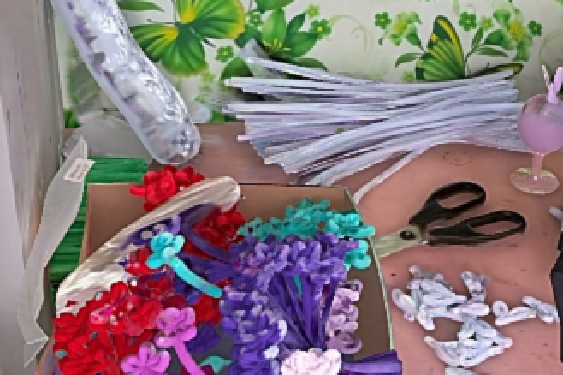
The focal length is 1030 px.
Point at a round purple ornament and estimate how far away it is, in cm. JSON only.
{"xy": [548, 124], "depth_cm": 102.2}
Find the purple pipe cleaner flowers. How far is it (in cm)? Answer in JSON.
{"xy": [245, 312], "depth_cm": 60.6}
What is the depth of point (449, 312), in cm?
89.5
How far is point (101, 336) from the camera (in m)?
0.648
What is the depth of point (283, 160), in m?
1.051
